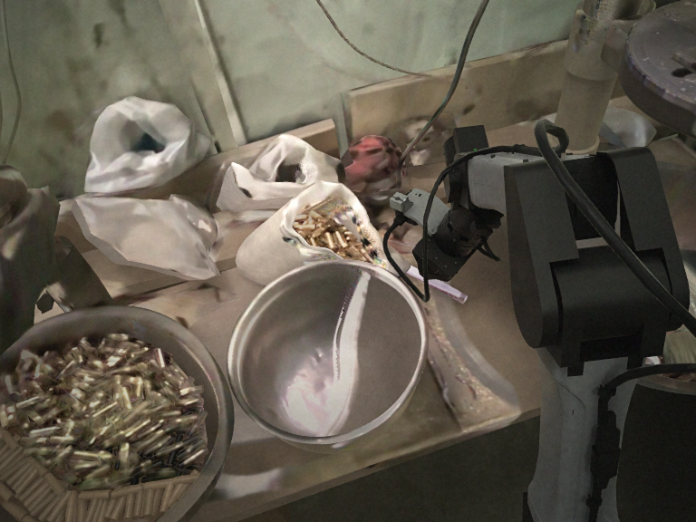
(1) I want to know how far the crumpled white bag at pixel x=141, y=233 is from the camera. (in cm)
Solution: 74.7 centimetres
(2) What's the as-the-crow-flies distance from the steel bowl at pixel x=311, y=359 to the crumpled white bag at pixel x=141, y=233, in cm?
Solution: 30.8 centimetres
(3) Between pixel x=132, y=515 and the steel bowl at pixel x=311, y=359, what's closest to the camera?
Solution: pixel x=132, y=515
(4) Camera distance of pixel x=669, y=255, in cm?
Solution: 32.2 centimetres
(5) How far into the scene is pixel x=30, y=352, counting from the camera, in cm?
Solution: 62.4 centimetres
(6) I'd like the distance from the camera to pixel x=129, y=124. (in cm)
Solution: 81.0 centimetres
